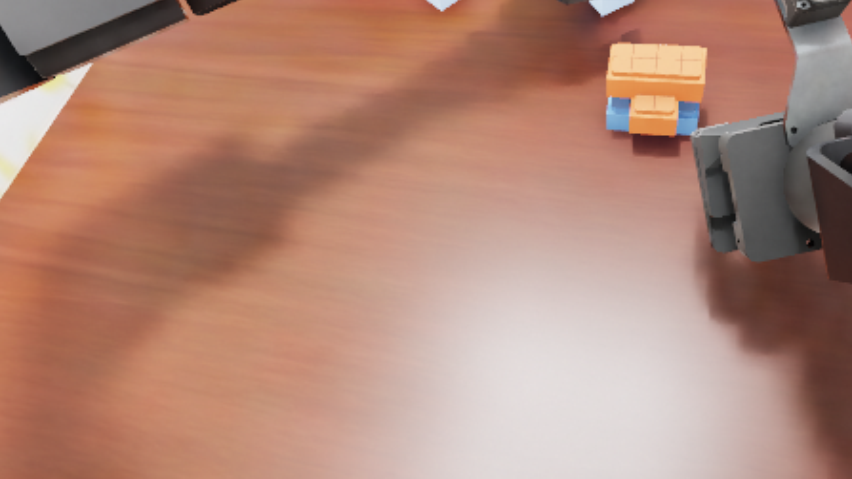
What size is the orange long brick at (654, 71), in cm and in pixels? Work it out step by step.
Real size ≈ 6.2 cm
Edges: (608, 69), (704, 74)
Size in the image = √((704 − 608)² + (74 − 69)²) = 96 px
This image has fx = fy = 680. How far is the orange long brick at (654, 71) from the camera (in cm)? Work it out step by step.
Distance = focal length × real size / size in the image = 680 × 6.2 / 96 = 43.9 cm
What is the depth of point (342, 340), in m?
0.45
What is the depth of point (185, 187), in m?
0.55
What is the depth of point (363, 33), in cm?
61.3
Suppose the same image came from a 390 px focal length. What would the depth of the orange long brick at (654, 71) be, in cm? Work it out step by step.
Distance = focal length × real size / size in the image = 390 × 6.2 / 96 = 25.2 cm
